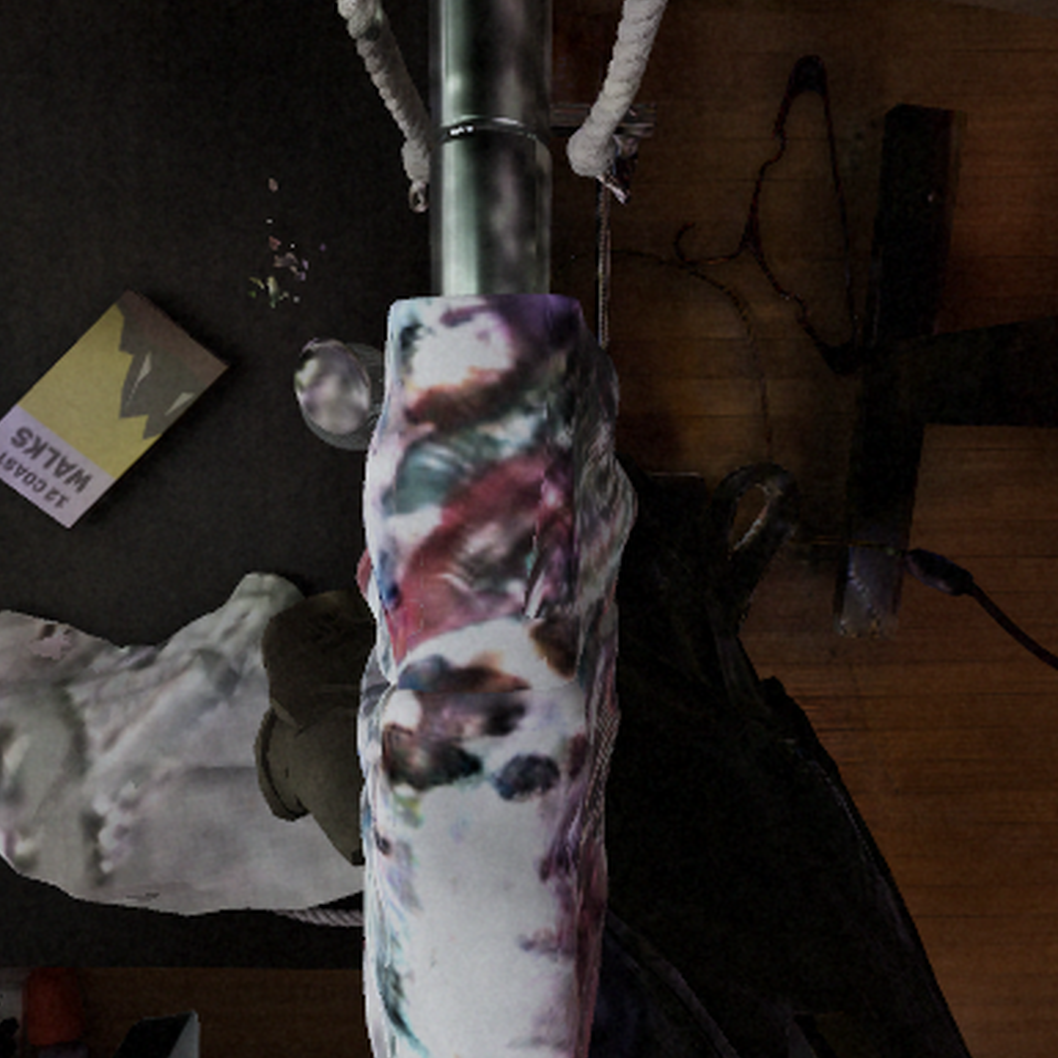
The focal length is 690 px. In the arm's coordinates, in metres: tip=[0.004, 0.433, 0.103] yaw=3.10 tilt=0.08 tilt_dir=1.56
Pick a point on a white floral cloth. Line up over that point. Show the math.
White floral cloth: pixel (498, 814)
Where the gripper would land: (496, 891)
Offset right in the image ≈ 0.000 m
Offset up in the image ≈ 0.014 m
Image right, in the arm's axes = (cos(yaw), sin(yaw)) = (cos(3.10), sin(3.10)) = (-0.999, 0.042)
Image up, in the arm's axes = (-sin(yaw), cos(yaw)) = (-0.042, -0.999)
Move = offset right × image right + offset up × image up = 0.000 × (-0.999, 0.042) + 0.014 × (-0.042, -0.999) = (-0.001, -0.014) m
Goal = tip + move = (0.004, 0.433) + (-0.001, -0.014) = (0.003, 0.419) m
Distance to move = √((-0.001)² + (-0.014)²) = 0.014 m
Lined up already (within 0.02 m)? 0.014 < 0.02, so yes
